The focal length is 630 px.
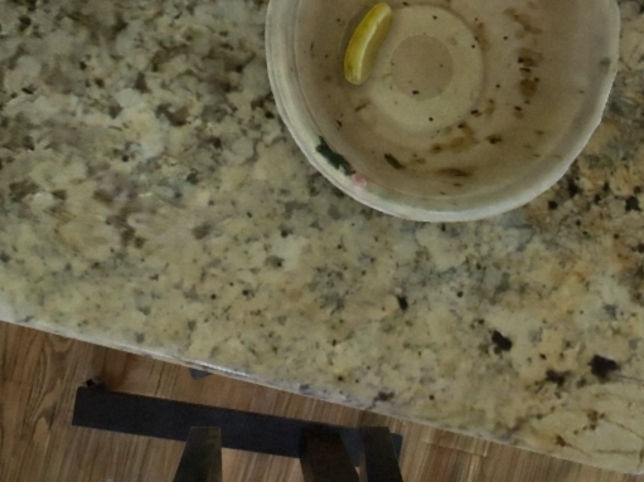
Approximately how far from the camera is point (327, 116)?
1.332 feet

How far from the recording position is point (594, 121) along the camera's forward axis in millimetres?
383

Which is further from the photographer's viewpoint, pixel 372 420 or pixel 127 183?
pixel 372 420

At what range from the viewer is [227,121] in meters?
0.429

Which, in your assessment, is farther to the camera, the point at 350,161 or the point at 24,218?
the point at 24,218

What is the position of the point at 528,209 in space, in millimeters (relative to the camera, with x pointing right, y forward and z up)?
(145, 454, 22)

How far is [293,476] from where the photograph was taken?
1.352 m

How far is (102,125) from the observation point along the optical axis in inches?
16.51

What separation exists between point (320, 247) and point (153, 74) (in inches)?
6.31

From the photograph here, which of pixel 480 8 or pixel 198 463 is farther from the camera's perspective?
pixel 480 8

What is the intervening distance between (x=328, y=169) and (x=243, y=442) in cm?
101.2

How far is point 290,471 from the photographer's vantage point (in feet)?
4.433

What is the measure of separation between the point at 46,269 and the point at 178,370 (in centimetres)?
94.9

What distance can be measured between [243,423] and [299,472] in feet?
0.648

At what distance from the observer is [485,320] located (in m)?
0.452

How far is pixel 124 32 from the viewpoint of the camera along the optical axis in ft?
1.380

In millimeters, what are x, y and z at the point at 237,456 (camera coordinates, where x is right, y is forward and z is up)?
(-183, 1338, -466)
